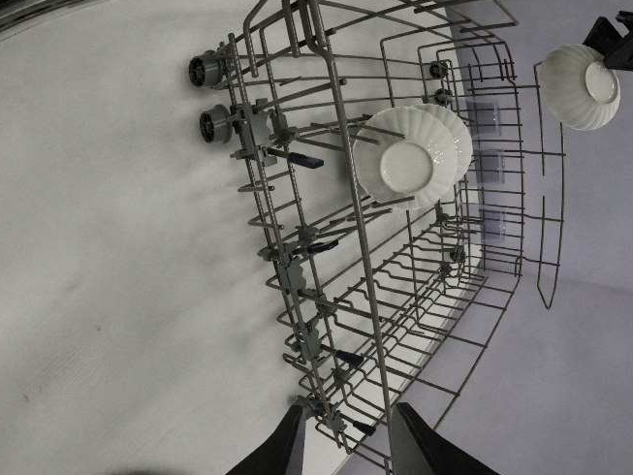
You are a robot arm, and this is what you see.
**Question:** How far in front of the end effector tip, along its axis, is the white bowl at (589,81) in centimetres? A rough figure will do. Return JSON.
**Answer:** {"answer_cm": 14}

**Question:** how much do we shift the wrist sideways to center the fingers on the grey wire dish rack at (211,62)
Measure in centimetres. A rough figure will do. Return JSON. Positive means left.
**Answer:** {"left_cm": 10}

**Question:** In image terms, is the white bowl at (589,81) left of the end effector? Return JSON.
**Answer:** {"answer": false}

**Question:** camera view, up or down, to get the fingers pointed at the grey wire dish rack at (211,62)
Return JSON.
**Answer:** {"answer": "up"}

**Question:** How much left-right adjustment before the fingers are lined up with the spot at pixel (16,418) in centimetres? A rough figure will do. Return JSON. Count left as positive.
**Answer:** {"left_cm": 26}

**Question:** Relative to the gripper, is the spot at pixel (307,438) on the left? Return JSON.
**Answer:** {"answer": true}

